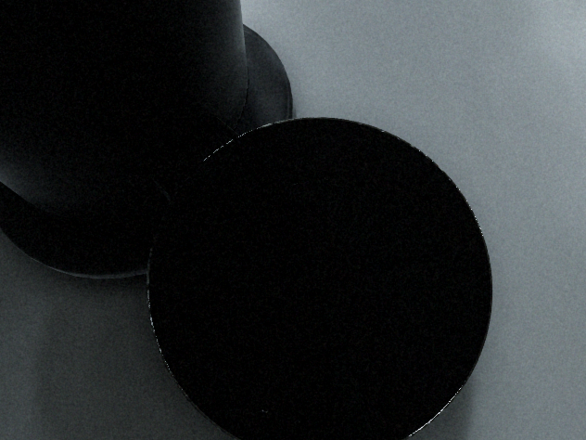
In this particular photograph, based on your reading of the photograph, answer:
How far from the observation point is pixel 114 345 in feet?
0.379

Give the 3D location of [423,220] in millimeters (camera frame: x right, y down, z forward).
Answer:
(34, 0, 97)

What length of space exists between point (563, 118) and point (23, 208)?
0.244 metres

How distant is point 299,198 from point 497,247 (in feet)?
0.283

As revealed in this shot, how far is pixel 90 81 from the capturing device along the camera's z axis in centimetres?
6.3

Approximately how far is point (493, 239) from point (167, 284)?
0.117 meters

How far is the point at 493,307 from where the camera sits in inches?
4.97

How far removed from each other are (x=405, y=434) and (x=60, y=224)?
0.124m

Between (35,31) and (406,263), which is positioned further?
(406,263)

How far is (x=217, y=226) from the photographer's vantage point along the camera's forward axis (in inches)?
3.71

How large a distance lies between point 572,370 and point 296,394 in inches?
4.68

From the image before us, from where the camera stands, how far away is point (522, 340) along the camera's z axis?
122mm

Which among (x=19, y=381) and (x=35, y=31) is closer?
(x=35, y=31)

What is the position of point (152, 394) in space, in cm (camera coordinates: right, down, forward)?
(-4.4, 5.7, 11.1)

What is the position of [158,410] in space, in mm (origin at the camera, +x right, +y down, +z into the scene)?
(-42, 62, 109)

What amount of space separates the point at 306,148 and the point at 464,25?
14.2cm

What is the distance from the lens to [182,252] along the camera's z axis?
92 mm

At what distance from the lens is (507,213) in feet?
0.456

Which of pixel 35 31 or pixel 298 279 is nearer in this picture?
pixel 35 31

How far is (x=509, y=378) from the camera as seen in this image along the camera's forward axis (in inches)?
4.63

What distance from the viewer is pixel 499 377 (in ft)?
0.386

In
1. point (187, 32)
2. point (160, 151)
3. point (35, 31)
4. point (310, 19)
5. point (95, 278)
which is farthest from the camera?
point (310, 19)

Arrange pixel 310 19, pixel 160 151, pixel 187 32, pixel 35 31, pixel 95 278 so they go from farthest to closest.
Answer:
pixel 310 19, pixel 95 278, pixel 160 151, pixel 187 32, pixel 35 31
